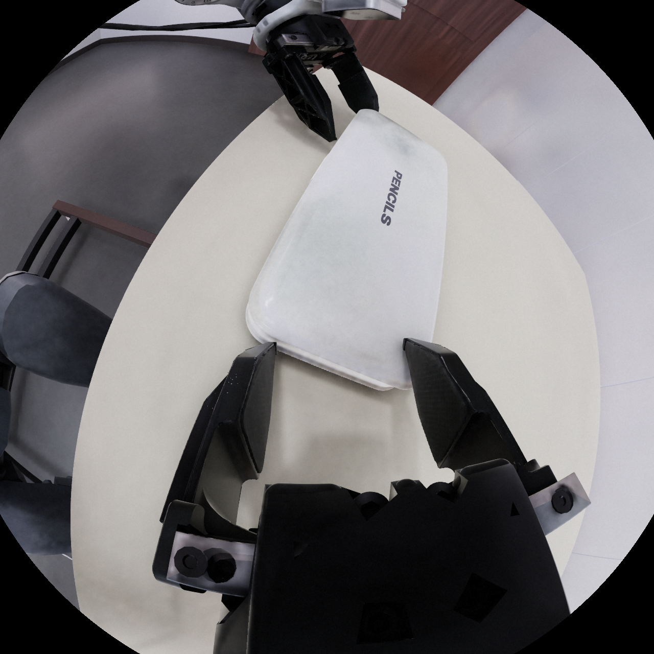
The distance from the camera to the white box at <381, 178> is 5.2 inches.
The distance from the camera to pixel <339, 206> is 4.5 inches.
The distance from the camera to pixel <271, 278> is 3.8 inches.
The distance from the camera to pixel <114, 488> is 2.9 inches.
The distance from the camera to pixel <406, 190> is 5.4 inches.
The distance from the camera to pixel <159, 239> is 4.2 inches.
